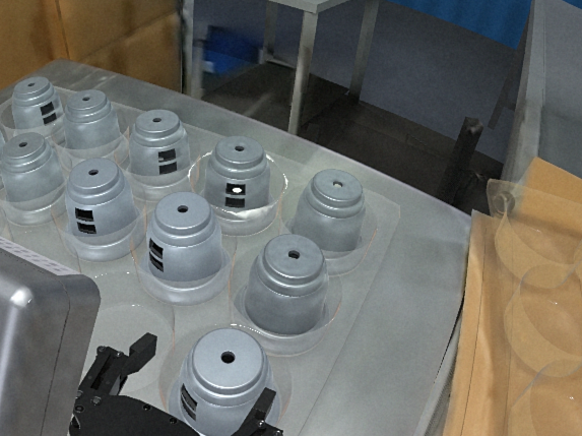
Could you tell me how far apart the brown cardboard sheet @ 491,334 and the point at 70,25 really are? Tell me briefly.
Answer:
116.4 centimetres
Camera distance of the brown cardboard sheet @ 491,334? Tell me briefly.
Answer:
40.7 centimetres from the camera.
Please report the distance between the lens and the point at 278,316. Tell me briefly.
Answer:
That's 38.3 centimetres.
Who's farther from the camera here, the point at 261,307 or the point at 448,356? Tell me briefly.
Answer:
The point at 448,356 is the farther one.
distance from camera to the point at 78,343? Tell me briefly.
Answer:
The depth is 8.7 centimetres.
Which sits in front relative to the camera, the point at 100,145 or the point at 334,215? Tell me briefly.
Answer:
Pretty sure it's the point at 334,215.
